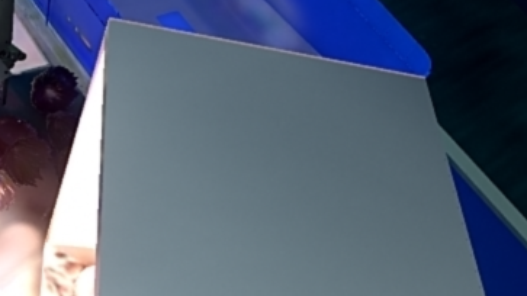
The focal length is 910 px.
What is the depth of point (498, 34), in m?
1.767
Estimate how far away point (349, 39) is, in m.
1.467
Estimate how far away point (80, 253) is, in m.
1.106
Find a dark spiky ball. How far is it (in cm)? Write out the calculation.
Position in the image: (48, 97)
Edge pixels: (32, 89), (73, 89)
Apparent size = 73 - 32 = 41 px
Physical size ~ 5.4 cm
Distance = focal length * physical size / apparent size = 910 * 5.4 / 41 = 119.9 cm
